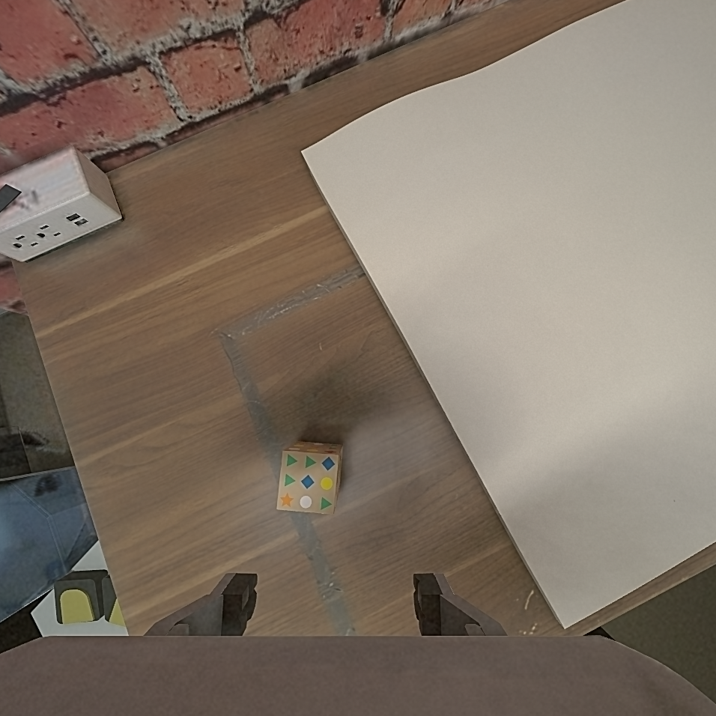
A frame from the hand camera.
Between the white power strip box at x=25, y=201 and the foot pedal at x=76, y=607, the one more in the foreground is the white power strip box.
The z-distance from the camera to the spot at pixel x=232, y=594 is 4.4 inches.
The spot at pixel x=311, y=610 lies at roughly 10.7 inches from the camera.
